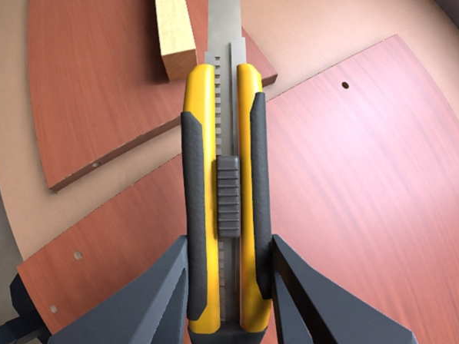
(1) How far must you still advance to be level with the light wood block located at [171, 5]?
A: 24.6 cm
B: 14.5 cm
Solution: B: 14.5 cm
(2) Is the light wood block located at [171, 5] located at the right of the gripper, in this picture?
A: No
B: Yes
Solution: A: No
